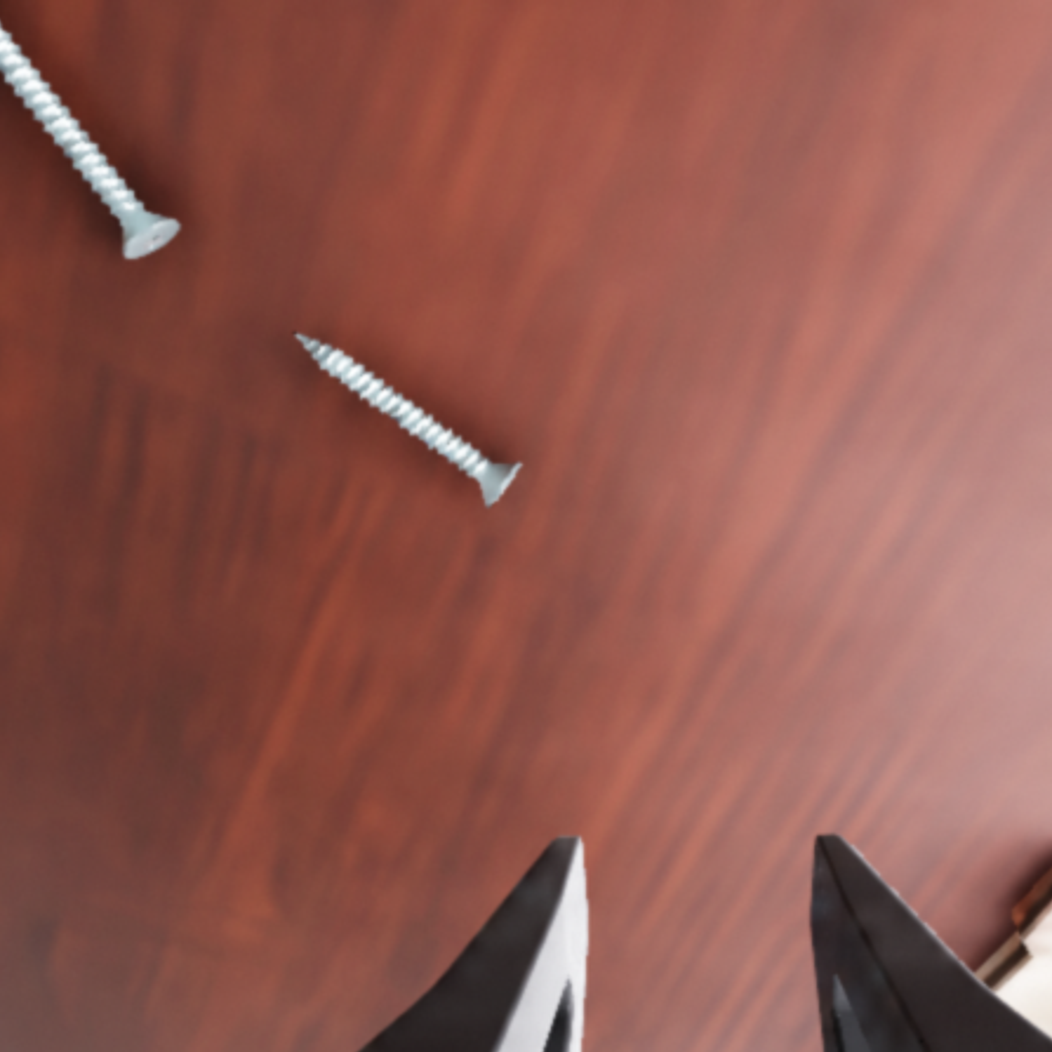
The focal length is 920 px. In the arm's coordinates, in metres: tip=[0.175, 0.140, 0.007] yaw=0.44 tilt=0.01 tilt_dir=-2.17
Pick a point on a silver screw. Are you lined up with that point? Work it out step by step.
Silver screw: pixel (57, 116)
Spot straight below the gripper: (694, 674)
Offset right in the image ~ -0.075 m
Offset up in the image ~ 0.082 m
Image right, in the arm's axes = (cos(yaw), sin(yaw)) = (cos(0.44), sin(0.44)) = (0.905, 0.426)
Image up, in the arm's axes = (-sin(yaw), cos(yaw)) = (-0.426, 0.905)
Move = offset right * image right + offset up * image up = -0.075 * (0.905, 0.426) + 0.082 * (-0.426, 0.905) = (-0.103, 0.042) m
Goal = tip + move = (0.175, 0.140) + (-0.103, 0.042) = (0.072, 0.182) m
Length of the move = sqrt((-0.103)**2 + 0.042**2) = 0.111 m
Lined up (within 0.02 m)? 0.111 >= 0.02, so no
